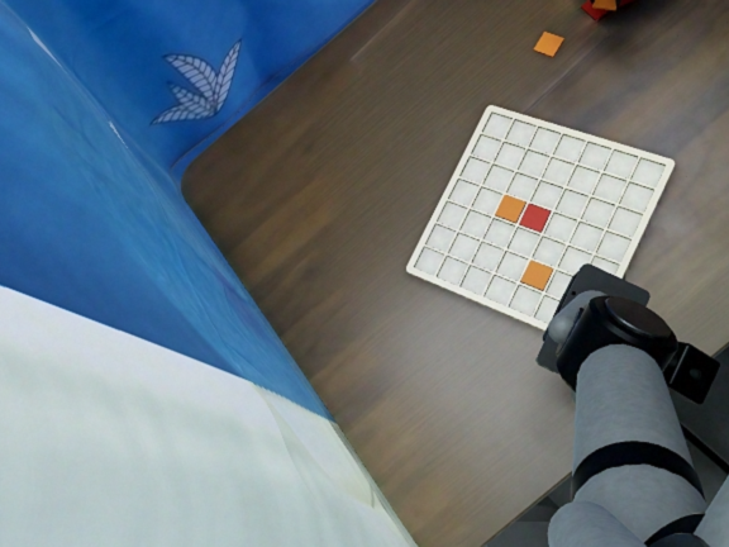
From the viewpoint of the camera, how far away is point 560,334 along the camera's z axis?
0.591m

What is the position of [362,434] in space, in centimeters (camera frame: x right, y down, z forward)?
(-0.2, 17.6, 84.1)

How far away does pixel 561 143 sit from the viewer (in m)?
0.860

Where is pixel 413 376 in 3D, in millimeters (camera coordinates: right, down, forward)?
(53, 112, 842)

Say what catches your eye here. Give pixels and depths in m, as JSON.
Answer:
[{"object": "white grid board", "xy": [596, 215], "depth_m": 0.824}]

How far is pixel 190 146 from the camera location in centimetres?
109.1

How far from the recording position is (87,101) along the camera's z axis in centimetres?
68.8

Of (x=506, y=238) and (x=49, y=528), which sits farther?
(x=506, y=238)

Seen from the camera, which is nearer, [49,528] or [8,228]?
[49,528]

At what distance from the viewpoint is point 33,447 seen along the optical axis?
0.346 metres

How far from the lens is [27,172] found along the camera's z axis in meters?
0.525

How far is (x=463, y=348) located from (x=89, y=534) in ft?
1.790

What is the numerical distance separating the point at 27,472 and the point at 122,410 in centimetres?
10.5

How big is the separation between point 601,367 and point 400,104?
0.554 m

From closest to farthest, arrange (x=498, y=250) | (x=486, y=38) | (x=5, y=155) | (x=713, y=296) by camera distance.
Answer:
(x=5, y=155)
(x=713, y=296)
(x=498, y=250)
(x=486, y=38)

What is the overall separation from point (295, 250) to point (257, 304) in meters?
0.080

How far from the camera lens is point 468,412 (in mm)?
811

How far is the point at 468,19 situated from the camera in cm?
95.1
